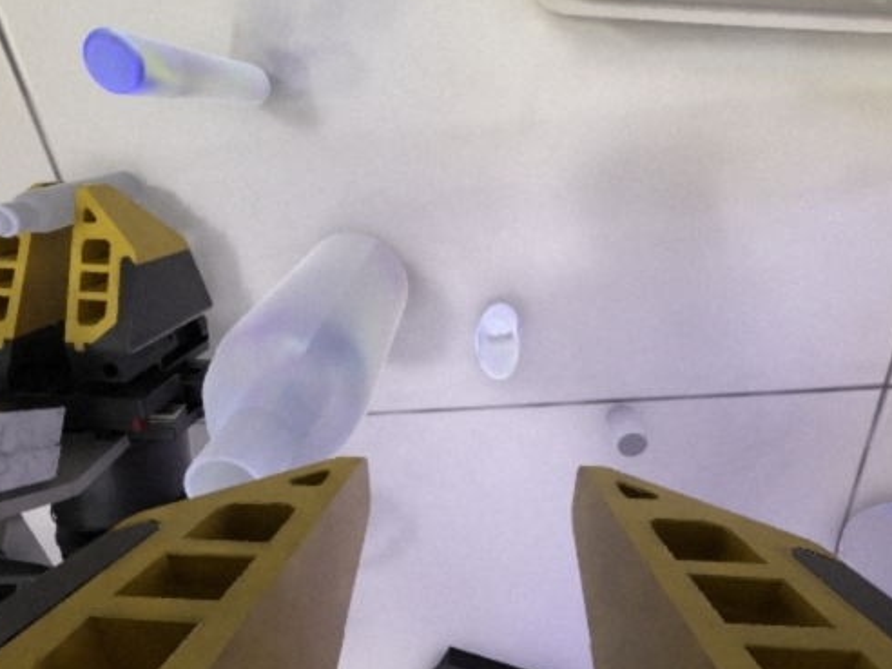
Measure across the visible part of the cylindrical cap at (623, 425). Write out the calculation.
Physical span ≈ 2.6 cm
Opposite edges: (615, 406), (636, 454)
Apparent span = √((636 - 615)² + (454 - 406)²) = 52 px
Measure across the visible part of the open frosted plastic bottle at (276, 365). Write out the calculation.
Physical span ≈ 4.8 cm
Opposite edges: (219, 345), (371, 400)
Apparent span = √((371 - 219)² + (400 - 345)²) = 162 px
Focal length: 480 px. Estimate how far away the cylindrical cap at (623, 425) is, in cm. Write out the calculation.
Depth = focal length · physical span / apparent span = 480 · 2.6 / 52 = 24.0 cm
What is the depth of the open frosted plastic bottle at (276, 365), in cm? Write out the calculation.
Depth = focal length · physical span / apparent span = 480 · 4.8 / 162 = 14.2 cm
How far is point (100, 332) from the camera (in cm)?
18.4
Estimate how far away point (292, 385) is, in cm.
13.4
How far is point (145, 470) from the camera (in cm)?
21.4
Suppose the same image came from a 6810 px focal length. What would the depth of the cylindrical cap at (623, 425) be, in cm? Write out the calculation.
Depth = focal length · physical span / apparent span = 6810 · 2.6 / 52 = 340.5 cm
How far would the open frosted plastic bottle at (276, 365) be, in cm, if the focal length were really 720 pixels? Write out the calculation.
Depth = focal length · physical span / apparent span = 720 · 4.8 / 162 = 21.3 cm
